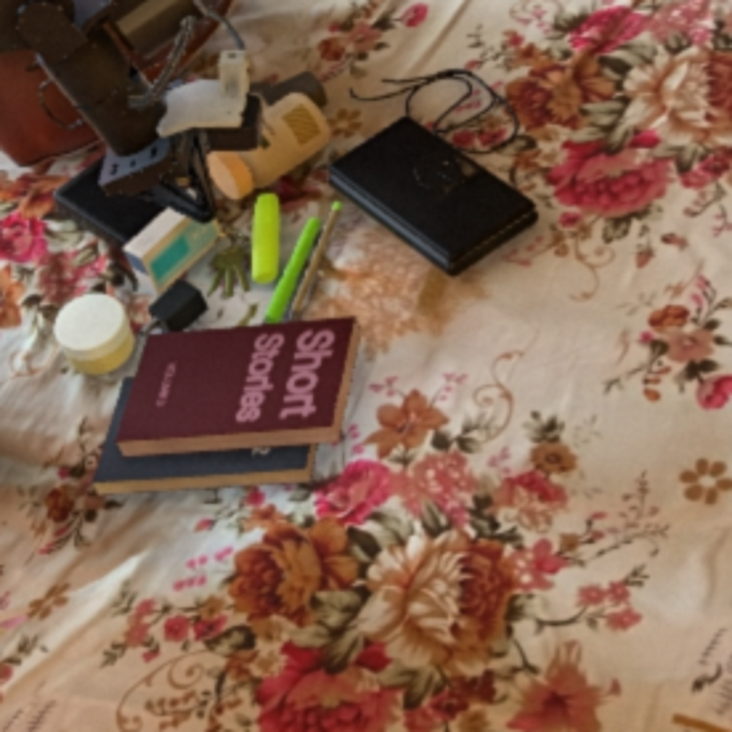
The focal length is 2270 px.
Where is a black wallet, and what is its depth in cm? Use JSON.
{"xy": [425, 186], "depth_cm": 191.6}
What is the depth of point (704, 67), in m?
1.974
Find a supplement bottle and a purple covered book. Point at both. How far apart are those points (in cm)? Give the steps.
Supplement bottle: at (303, 120), depth ≈ 201.1 cm
Purple covered book: at (234, 367), depth ≈ 182.7 cm
Gap in the image plane ≈ 21.4 cm
Depth gap = 201.1 − 182.7 = 18.4 cm
Straight-line distance = √(gap in the image plane² + depth gap²) = √(21.4² + 18.4²) = 28.2 cm
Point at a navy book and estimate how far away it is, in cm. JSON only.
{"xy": [295, 457], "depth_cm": 175.8}
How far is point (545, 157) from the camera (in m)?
1.947
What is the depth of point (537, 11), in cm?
211.7
